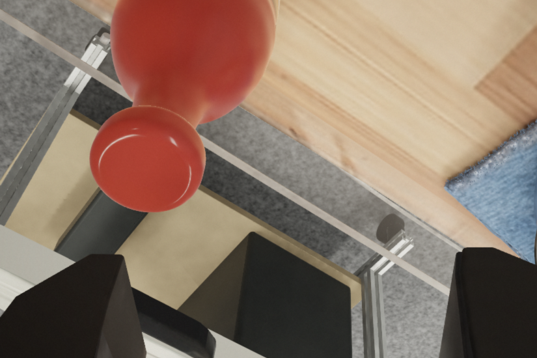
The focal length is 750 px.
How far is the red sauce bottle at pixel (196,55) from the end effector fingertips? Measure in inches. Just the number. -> 2.1
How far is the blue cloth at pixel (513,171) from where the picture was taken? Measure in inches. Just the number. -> 9.6
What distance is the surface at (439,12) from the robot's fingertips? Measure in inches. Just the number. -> 5.4
